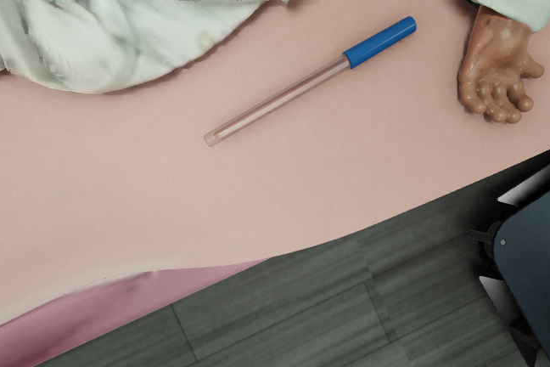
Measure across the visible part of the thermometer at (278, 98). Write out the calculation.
Real size ≈ 12.4 cm
Edge pixels: (204, 140), (415, 22)
Apparent size = sqrt((415 - 204)^2 + (140 - 22)^2) = 242 px
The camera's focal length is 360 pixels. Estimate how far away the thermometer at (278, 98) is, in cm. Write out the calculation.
Distance from the camera = focal length * real size / apparent size = 360 * 12.4 / 242 = 18.4 cm
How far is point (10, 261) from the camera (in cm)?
17.7
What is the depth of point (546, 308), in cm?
73.7
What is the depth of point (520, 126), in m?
0.21
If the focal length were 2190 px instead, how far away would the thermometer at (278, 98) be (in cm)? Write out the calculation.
Distance from the camera = focal length * real size / apparent size = 2190 * 12.4 / 242 = 112.2 cm
